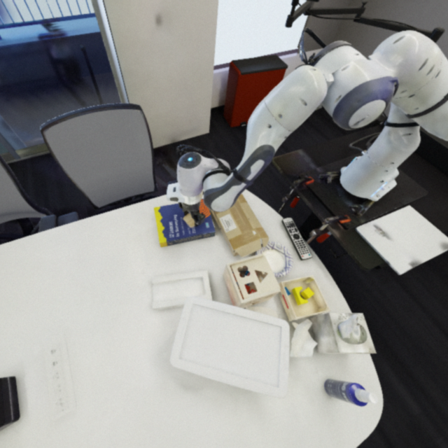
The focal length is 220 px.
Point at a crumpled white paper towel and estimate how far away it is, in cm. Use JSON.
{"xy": [299, 341], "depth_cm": 71.3}
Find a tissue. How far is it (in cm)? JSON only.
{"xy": [345, 330], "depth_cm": 63.8}
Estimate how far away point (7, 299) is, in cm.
82.1
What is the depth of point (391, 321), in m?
1.515
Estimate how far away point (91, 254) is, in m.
0.920
